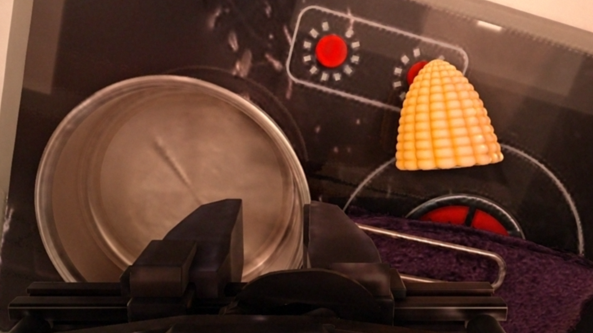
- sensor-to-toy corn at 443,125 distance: 16 cm
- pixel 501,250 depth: 18 cm
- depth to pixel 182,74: 19 cm
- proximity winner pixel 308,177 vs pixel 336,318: pixel 336,318
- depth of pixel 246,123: 19 cm
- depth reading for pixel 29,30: 18 cm
